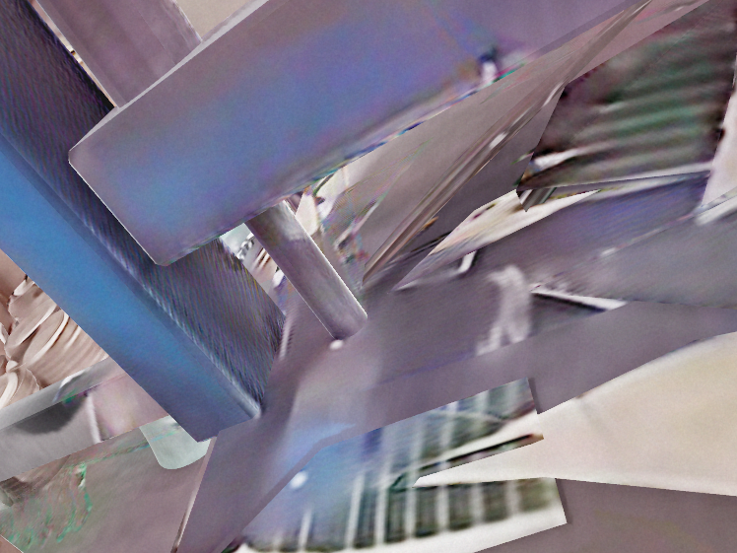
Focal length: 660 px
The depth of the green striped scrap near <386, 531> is 19 cm.
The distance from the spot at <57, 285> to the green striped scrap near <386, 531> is 16 cm.
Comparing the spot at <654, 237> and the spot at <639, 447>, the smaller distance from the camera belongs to the spot at <639, 447>.
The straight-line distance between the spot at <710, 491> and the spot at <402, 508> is 8 cm.
